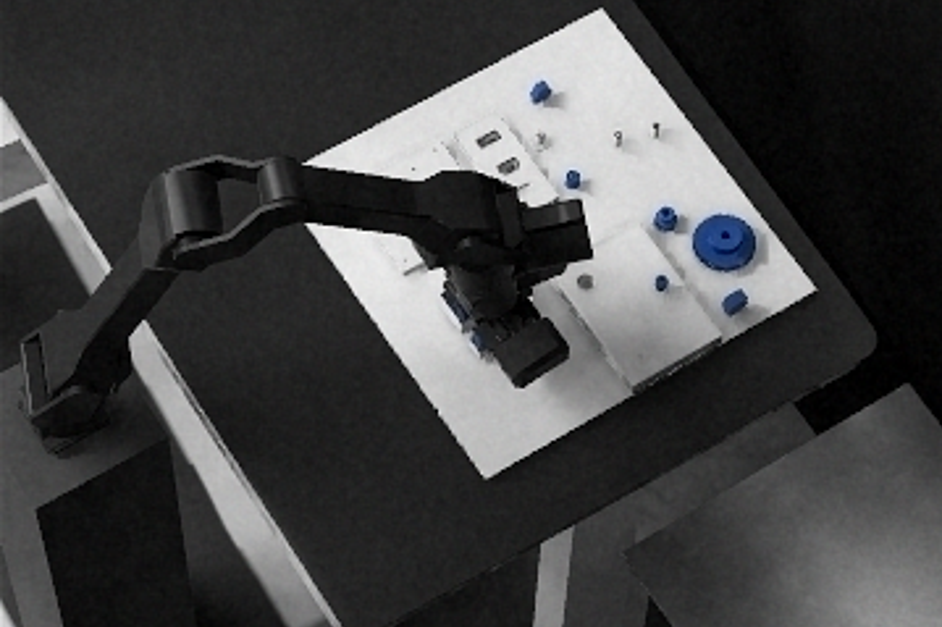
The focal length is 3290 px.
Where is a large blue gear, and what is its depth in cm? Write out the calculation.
Position in the image: (728, 247)
Endpoints: (692, 237), (755, 248)
Span in the image = sqrt((755 - 692)^2 + (248 - 237)^2) = 64 px
Real span ≈ 6.3 cm
Depth = focal length * real span / span in the image = 3290 * 6.3 / 64 = 323.9 cm
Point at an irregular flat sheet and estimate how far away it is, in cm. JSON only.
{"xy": [840, 607], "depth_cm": 329.7}
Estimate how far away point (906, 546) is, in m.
3.337
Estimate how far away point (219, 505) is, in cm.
368.3
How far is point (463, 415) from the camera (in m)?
3.120
